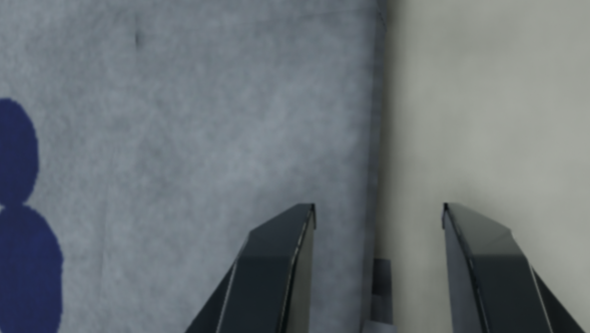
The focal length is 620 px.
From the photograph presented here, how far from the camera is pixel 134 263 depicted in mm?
160

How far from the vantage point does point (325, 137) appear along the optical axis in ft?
0.42

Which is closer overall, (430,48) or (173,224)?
(430,48)

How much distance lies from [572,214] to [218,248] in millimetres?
77

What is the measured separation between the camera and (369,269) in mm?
123

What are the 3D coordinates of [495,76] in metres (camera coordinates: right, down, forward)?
(0.040, -0.018, 0.119)

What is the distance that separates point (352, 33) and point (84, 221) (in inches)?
3.81

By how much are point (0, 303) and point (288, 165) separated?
126 mm

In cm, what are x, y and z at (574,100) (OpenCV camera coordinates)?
(5.2, -1.2, 11.0)

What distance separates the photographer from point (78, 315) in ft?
0.59

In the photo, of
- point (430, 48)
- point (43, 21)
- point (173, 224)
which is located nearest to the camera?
point (430, 48)

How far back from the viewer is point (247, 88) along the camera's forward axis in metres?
0.14

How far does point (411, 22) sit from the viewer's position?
0.13m

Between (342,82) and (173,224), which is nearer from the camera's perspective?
(342,82)

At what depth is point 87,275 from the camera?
177 mm

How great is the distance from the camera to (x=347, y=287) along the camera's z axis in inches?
4.87

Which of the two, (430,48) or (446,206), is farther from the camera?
(430,48)

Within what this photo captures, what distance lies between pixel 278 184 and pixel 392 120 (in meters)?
0.03

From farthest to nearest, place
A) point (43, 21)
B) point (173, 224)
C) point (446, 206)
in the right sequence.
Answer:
point (43, 21), point (173, 224), point (446, 206)

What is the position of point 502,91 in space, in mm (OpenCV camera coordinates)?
(41, -15, 118)

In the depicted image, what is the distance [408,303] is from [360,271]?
0.063ft

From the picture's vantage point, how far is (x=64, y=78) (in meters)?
0.18
